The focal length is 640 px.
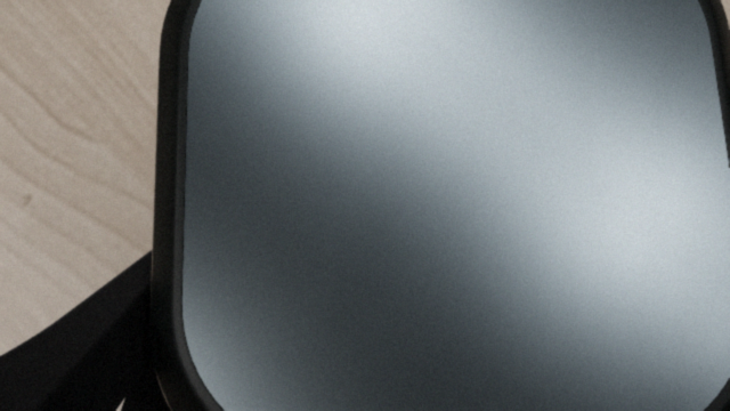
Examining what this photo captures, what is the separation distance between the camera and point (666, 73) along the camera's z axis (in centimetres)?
7.8

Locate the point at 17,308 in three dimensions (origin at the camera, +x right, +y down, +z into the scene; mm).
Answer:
(-98, 29, 182)

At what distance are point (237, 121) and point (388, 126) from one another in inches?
0.71

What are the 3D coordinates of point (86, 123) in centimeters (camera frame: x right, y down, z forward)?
(-8.3, -2.4, 19.2)

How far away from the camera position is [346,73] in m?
0.078

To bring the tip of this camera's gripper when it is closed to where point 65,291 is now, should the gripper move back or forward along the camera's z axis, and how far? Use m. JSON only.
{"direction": "forward", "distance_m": 0.080}

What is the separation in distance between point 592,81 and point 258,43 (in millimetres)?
41

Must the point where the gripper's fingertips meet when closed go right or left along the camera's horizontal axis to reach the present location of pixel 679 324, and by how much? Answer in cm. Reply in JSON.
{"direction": "right", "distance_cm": 2.4}

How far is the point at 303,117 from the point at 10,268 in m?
0.145

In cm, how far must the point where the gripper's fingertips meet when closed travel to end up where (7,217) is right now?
14.3

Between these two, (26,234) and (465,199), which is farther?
(26,234)

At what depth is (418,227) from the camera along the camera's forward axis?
74 mm

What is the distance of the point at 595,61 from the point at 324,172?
3.6cm

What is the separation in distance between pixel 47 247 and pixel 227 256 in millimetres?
135

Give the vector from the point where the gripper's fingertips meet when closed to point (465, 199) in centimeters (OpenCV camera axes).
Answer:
(0.0, -1.0, -2.8)

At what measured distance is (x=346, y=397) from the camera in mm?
70

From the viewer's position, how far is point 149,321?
75 millimetres

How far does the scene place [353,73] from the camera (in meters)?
0.078

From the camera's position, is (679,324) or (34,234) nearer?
(679,324)

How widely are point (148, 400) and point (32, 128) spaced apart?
0.440 feet

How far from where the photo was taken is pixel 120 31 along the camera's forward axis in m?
0.198

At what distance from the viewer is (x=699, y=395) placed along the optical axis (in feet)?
0.232

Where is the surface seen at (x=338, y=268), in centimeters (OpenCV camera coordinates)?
(-0.3, 0.7, 7.3)

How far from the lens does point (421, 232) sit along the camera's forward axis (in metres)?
0.074

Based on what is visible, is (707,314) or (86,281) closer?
(707,314)
